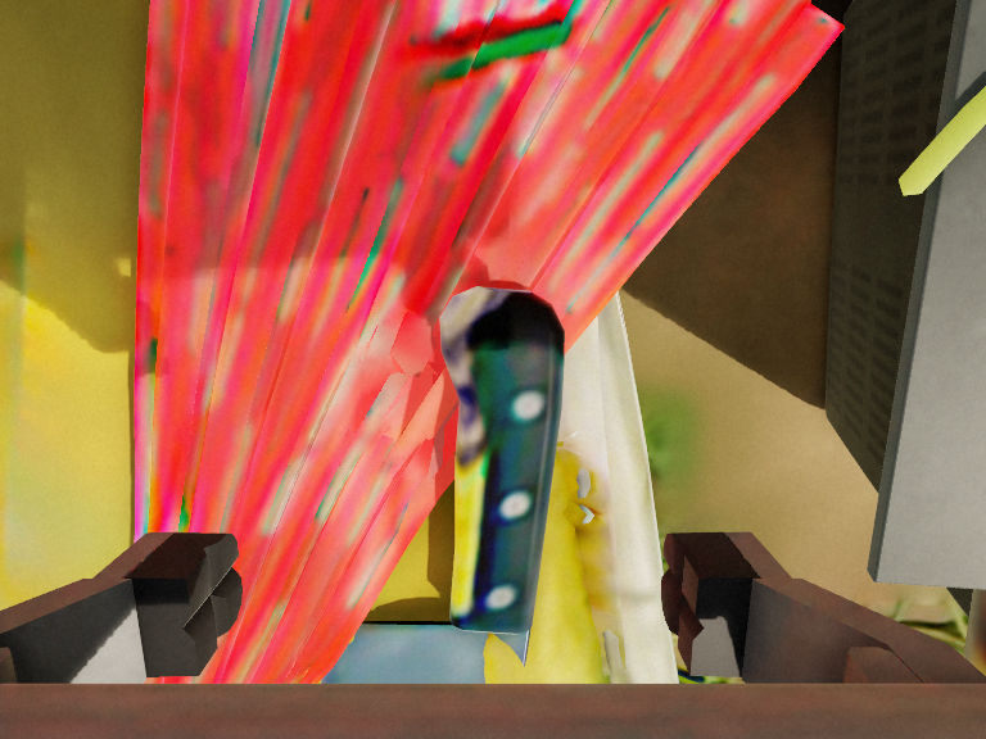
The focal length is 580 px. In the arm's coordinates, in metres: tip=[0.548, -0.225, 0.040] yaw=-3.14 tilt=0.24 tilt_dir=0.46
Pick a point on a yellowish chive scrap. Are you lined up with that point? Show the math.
Yellowish chive scrap: at (964, 126)
Spot straight below the gripper: (508, 436)
Error right in the picture ≈ 0.124 m
Error up in the picture ≈ 0.083 m
Picture right, in the arm's axes = (cos(yaw), sin(yaw)) = (cos(-3.14), sin(-3.14)) = (-1.000, -0.002)
Picture up, in the arm's axes = (-sin(yaw), cos(yaw)) = (0.002, -1.000)
Move = error right × picture right + error up × picture up = 0.124 × (-1.000, -0.002) + 0.083 × (0.002, -1.000) = (-0.124, -0.083) m
Goal = tip + move = (0.548, -0.225) + (-0.124, -0.083) = (0.424, -0.308) m
Distance to move = √((-0.124)² + (-0.083)²) = 0.149 m
Lined up (within 0.02 m)? 0.149 ≥ 0.02, so no
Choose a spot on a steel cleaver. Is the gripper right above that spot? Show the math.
Steel cleaver: at (506, 468)
Spot straight below the gripper: (508, 436)
Error right in the picture ≈ 0.000 m
Error up in the picture ≈ -0.010 m
Picture right, in the arm's axes = (cos(yaw), sin(yaw)) = (cos(-3.14), sin(-3.14)) = (-1.000, -0.002)
Picture up, in the arm's axes = (-sin(yaw), cos(yaw)) = (0.002, -1.000)
Move = error right × picture right + error up × picture up = 0.000 × (-1.000, -0.002) + (-0.010) × (0.002, -1.000) = (0.000, 0.010) m
Goal = tip + move = (0.548, -0.225) + (0.000, 0.010) = (0.548, -0.215) m
Distance to move = √(0.000² + 0.010²) = 0.010 m
Lined up (within 0.02 m)? 0.010 < 0.02, so yes
